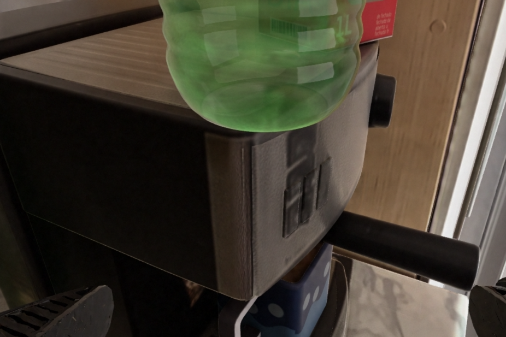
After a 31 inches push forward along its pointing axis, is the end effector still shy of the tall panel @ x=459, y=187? no
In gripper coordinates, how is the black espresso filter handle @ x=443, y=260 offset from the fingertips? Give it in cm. 9.9 centimetres right, 6.3 centimetres down, 11.7 centimetres forward
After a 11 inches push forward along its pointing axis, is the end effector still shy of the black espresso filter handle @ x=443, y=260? no
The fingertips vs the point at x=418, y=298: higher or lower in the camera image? higher
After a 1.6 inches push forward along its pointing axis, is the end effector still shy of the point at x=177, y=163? yes
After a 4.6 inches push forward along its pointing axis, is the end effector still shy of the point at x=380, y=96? yes
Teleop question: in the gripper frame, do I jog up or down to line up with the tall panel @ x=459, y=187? down
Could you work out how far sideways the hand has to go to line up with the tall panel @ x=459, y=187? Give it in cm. 20.7 centimetres right
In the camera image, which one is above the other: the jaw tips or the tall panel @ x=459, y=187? the tall panel @ x=459, y=187
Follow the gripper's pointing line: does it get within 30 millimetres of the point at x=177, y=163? no
